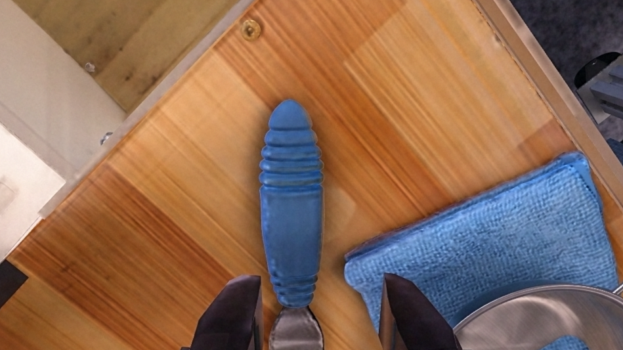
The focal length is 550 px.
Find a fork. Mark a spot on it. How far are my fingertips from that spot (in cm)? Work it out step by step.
Where the fingertips would meet: pixel (321, 302), depth ≈ 19.0 cm
Fork: pixel (281, 233), depth ≈ 21.2 cm
Ahead = object depth - fingertip depth = 21.2 - 19.0 = 2.2 cm
Right of the fingertips ≈ -1.5 cm
Down from the fingertips ≈ -2.5 cm
Straight-line distance = √(ahead² + right² + down²) = √(2.2² + (-1.5)² + (-2.5)²) = 3.7 cm
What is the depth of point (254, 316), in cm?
15.9
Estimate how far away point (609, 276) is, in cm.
23.5
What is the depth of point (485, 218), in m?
0.219
